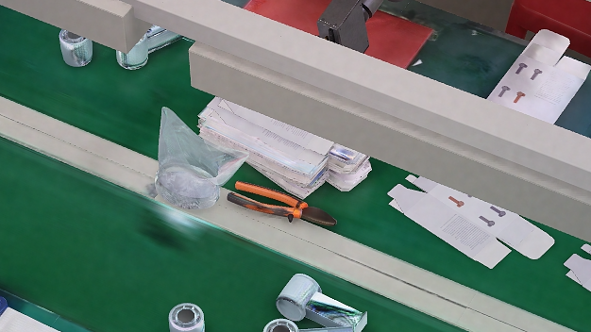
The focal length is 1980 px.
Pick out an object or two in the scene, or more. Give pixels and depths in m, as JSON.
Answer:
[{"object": "orange handled pliers", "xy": [305, 212], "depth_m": 3.503}, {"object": "flattened white cardboard box", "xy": [441, 203], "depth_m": 3.535}, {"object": "clear plastic bag", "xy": [177, 174], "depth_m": 3.487}, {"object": "fan", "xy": [298, 304], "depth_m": 3.321}]

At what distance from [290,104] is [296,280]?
122.3 centimetres

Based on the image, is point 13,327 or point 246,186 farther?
point 246,186

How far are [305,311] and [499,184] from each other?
130.2 centimetres

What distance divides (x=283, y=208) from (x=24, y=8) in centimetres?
129.3

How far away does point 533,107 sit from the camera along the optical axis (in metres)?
3.612

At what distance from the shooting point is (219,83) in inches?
86.27

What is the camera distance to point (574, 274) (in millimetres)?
3419

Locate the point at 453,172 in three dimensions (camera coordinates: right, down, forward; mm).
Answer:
(167, 6, 2090)

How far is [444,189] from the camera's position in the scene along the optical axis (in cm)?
355.9

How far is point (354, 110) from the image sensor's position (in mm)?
2111

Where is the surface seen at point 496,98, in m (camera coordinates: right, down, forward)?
(0.367, -0.124, 3.630)

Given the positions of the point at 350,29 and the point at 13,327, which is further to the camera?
the point at 350,29

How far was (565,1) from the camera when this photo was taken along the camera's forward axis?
432.0 cm

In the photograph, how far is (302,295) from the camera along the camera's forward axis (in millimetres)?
3329

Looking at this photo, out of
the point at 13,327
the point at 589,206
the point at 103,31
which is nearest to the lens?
the point at 589,206

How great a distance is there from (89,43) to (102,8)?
158.1 cm

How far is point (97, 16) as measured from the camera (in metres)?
2.208
